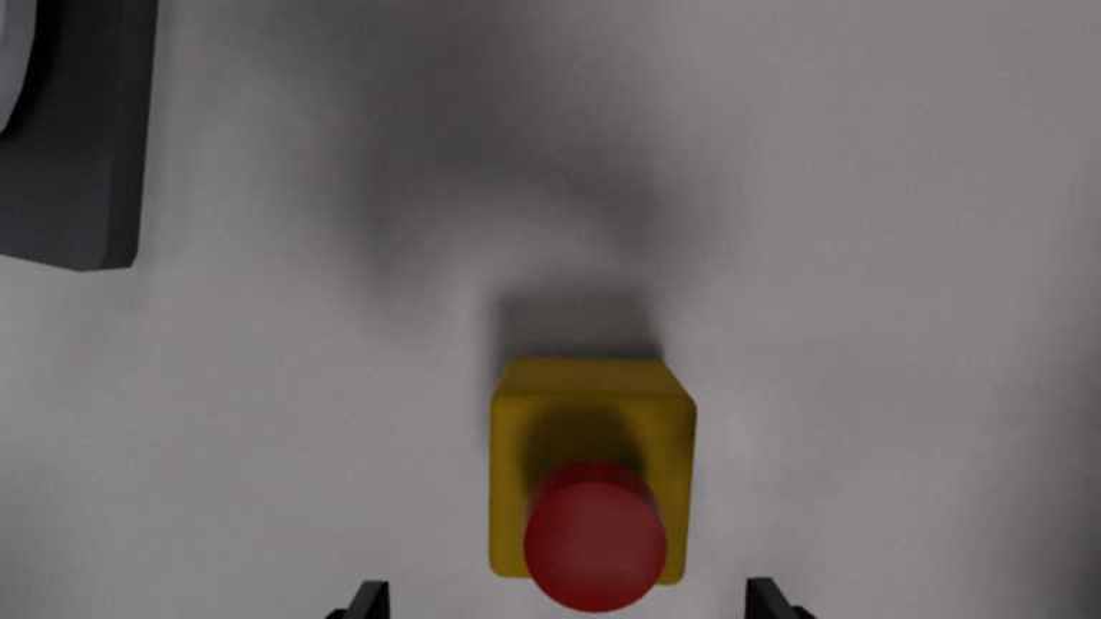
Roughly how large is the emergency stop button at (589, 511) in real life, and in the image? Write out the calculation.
Actual size: about 8.7 cm
Endpoints: (586, 611), (595, 358)
Apparent size = sqrt((595 - 586)^2 + (611 - 358)^2) = 253 px
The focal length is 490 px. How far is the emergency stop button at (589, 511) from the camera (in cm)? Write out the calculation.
Depth = focal length * actual size / apparent size = 490 * 8.7 / 253 = 16.8 cm
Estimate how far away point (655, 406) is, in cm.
16.0
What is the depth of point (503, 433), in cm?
16.2
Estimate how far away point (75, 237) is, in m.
0.198
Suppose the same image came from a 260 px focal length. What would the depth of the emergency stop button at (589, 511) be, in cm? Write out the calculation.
Depth = focal length * actual size / apparent size = 260 * 8.7 / 253 = 8.9 cm
